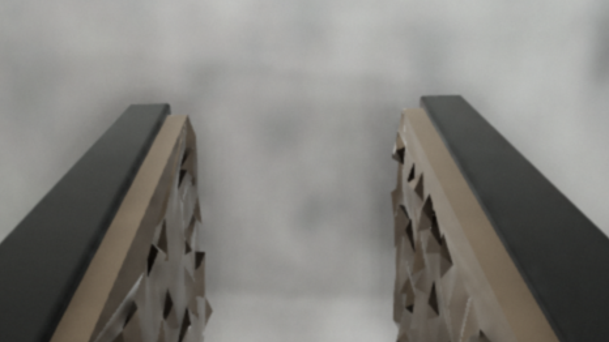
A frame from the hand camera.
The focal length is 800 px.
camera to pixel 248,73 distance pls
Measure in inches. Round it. 3
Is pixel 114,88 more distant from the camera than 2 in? Yes
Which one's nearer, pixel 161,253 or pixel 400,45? pixel 161,253
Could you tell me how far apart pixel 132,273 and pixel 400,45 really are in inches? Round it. 2
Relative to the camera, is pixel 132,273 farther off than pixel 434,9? No
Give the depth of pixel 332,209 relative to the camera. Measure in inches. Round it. 4
